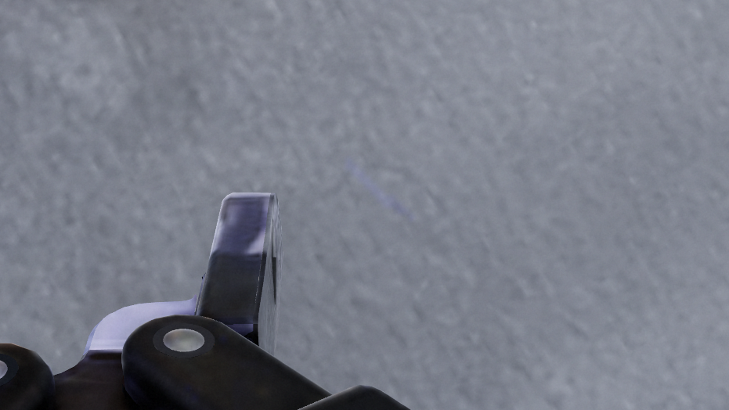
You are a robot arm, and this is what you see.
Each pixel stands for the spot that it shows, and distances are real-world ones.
Prompt: I'd like to know the distance between pixel (653, 189) and pixel (575, 237).
Response: About 0.8 inches.

Prompt: What depth does the camera see pixel (266, 107) at?
Response: About 9.6 inches.

Prompt: Please compare pixel (575, 237) and pixel (132, 372) and say which is nearer to the camera.
Response: Pixel (132, 372).

